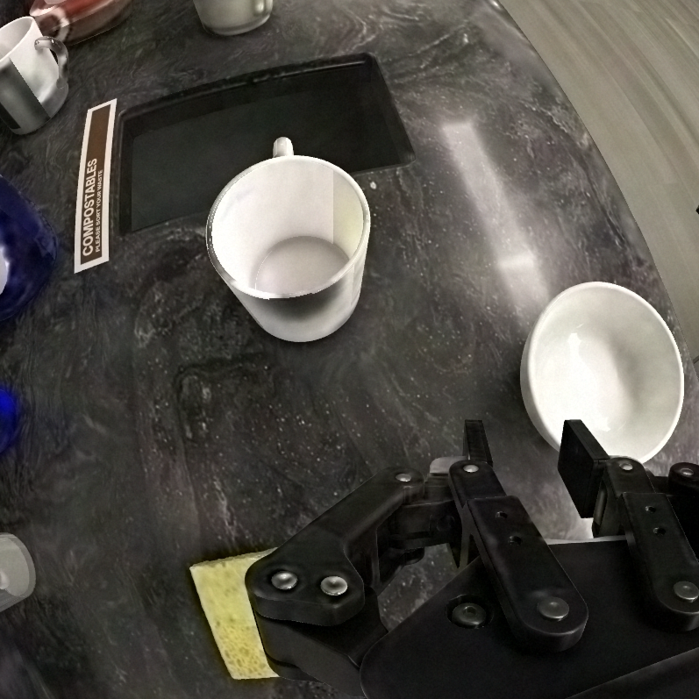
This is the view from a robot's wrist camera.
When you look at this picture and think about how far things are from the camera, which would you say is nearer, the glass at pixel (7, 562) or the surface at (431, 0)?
Going with the glass at pixel (7, 562).
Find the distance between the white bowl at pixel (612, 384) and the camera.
Its depth is about 10.5 inches.
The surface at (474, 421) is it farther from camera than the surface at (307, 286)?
no
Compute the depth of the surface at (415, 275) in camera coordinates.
Maybe 11.6 inches.
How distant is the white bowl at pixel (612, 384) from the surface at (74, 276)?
I get 16.1 inches.
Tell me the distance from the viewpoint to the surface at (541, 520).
Looks like 10.0 inches.
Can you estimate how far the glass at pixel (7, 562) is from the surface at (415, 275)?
Best guess: 14.0 inches.
